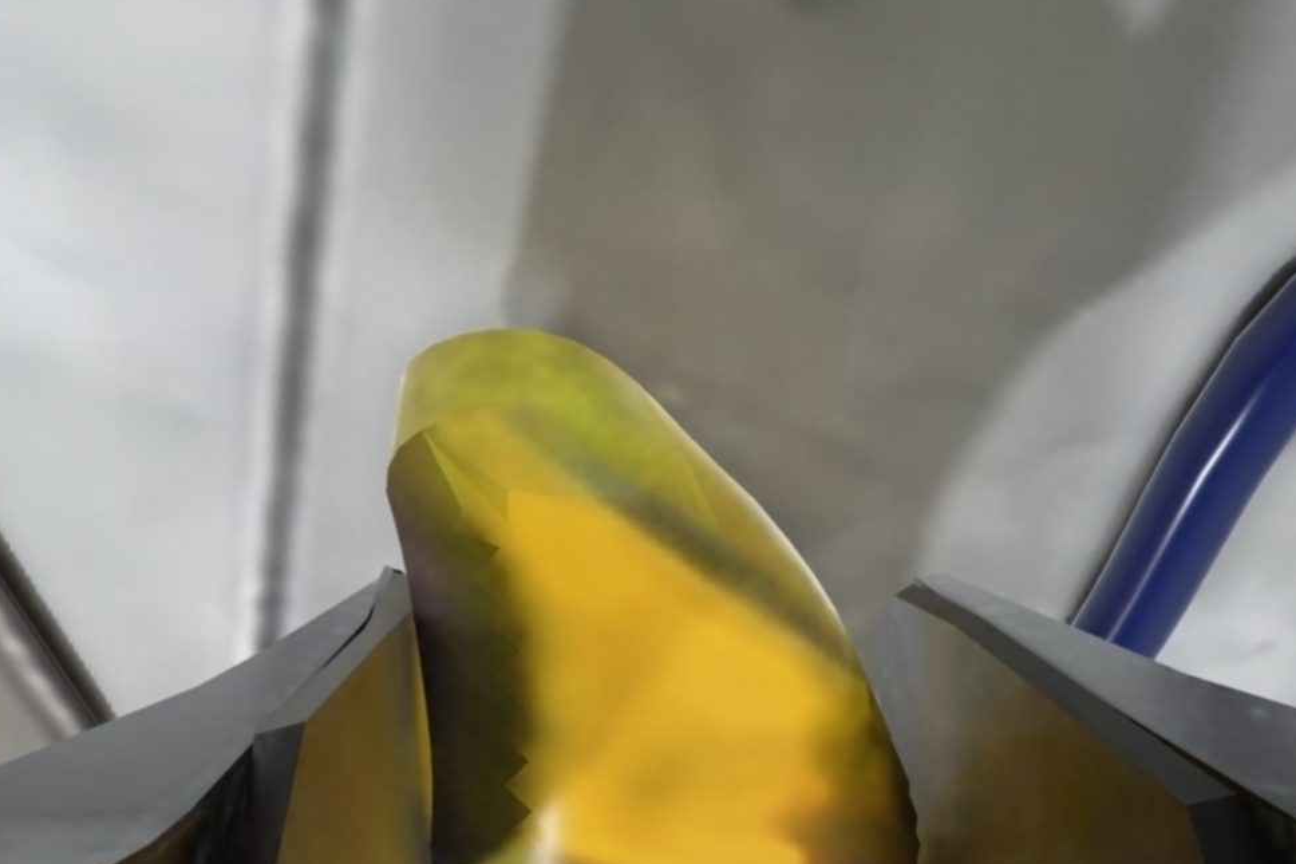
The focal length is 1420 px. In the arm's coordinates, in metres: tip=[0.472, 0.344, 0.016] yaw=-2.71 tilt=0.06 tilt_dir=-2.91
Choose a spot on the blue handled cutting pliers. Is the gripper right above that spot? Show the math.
Blue handled cutting pliers: pixel (1181, 531)
Where the gripper would land: (637, 379)
Offset right in the image ≈ 0.053 m
Offset up in the image ≈ -0.016 m
Image right, in the arm's axes = (cos(yaw), sin(yaw)) = (cos(-2.71), sin(-2.71)) = (-0.908, -0.418)
Image up, in the arm's axes = (-sin(yaw), cos(yaw)) = (0.418, -0.908)
Move = offset right × image right + offset up × image up = 0.053 × (-0.908, -0.418) + (-0.016) × (0.418, -0.908) = (-0.055, -0.008) m
New position = tip + move = (0.472, 0.344) + (-0.055, -0.008) = (0.417, 0.336) m
Length of the move = √((-0.055)² + (-0.008)²) = 0.056 m
Lined up (within 0.02 m)? 0.056 ≥ 0.02, so no
